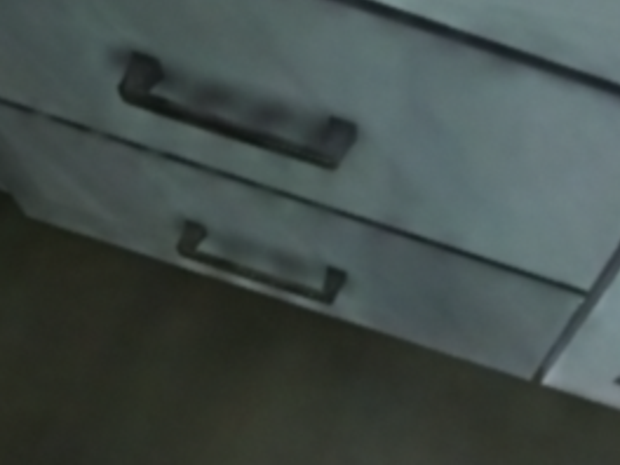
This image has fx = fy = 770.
Query: I need to know which is nearer the camera, the point at (369, 8) or the drawer at (90, 193).
Result: point at (369, 8)
Query: Estimate depth: the point at (113, 210). Measure in m. Just the number.
Result: 0.759
Query: Tell me the distance from the camera to the point at (517, 45). Measure in m. Just the number.
Result: 0.390
Query: Give me the range from the camera to the point at (430, 290). Measure in m. Just the number.
Result: 0.653
